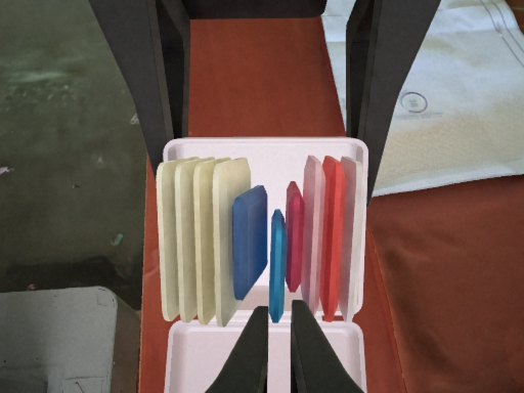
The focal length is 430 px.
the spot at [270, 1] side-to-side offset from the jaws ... 0.2 inches to the left
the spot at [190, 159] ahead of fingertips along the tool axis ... 1.2 inches
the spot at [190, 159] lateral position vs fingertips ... 1.0 inches to the left
